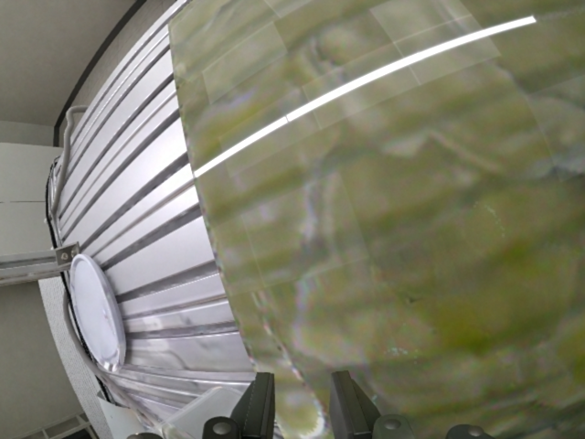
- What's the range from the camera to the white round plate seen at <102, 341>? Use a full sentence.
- The range from the camera to the white round plate seen at <102, 341> is 256 mm.
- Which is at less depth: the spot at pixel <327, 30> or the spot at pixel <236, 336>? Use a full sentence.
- Looking at the spot at pixel <327, 30> and the spot at pixel <236, 336>, the camera sits closer to the spot at pixel <327, 30>.
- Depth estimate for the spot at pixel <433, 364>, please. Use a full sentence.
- The range from the camera to the spot at pixel <433, 364> is 114 mm.
